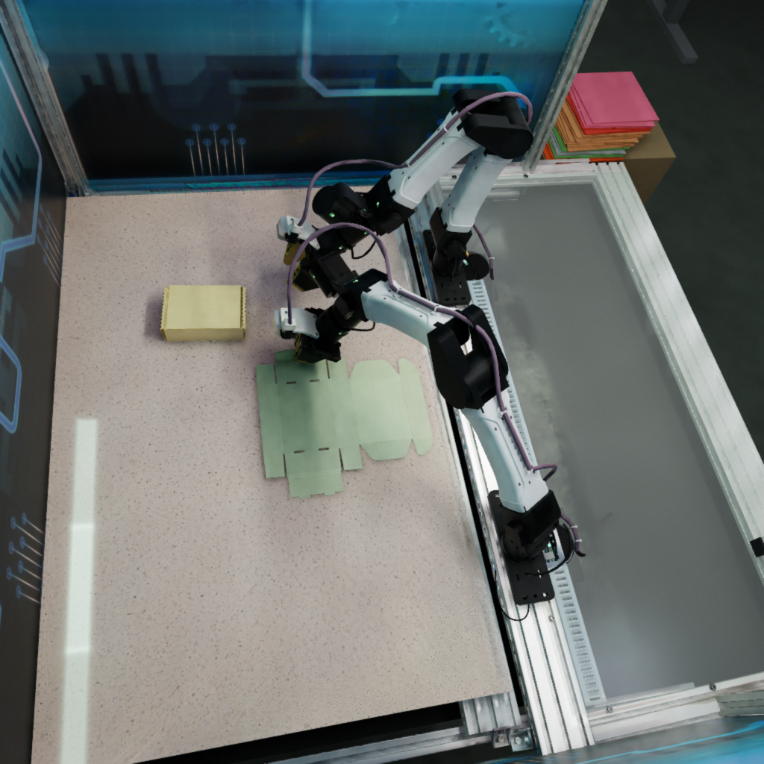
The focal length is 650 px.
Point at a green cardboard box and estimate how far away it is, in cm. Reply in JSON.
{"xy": [388, 426], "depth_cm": 124.0}
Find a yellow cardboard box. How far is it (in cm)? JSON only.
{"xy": [198, 310], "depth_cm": 126.5}
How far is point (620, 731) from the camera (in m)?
1.038
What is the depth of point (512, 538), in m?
1.043
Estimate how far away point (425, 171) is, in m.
1.130
